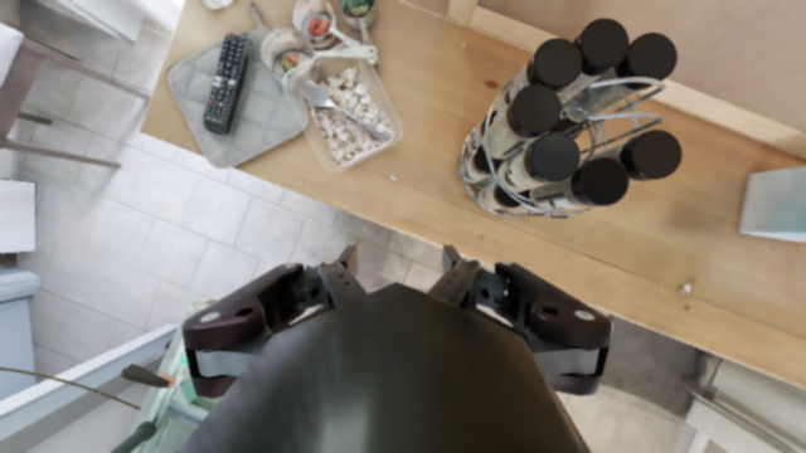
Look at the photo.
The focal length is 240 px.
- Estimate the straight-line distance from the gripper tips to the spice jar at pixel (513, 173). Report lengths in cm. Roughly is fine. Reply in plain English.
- 16 cm away.
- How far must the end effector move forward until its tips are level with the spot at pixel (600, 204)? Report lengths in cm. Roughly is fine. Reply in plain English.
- 4 cm along the approach axis.
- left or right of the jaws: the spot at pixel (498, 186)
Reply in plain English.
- I'm going with right.
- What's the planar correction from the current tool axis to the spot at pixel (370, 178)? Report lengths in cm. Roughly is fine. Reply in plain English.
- Shift it 6 cm left and 6 cm up.
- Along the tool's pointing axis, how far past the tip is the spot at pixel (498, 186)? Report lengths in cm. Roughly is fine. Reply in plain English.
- About 18 cm, forward only.
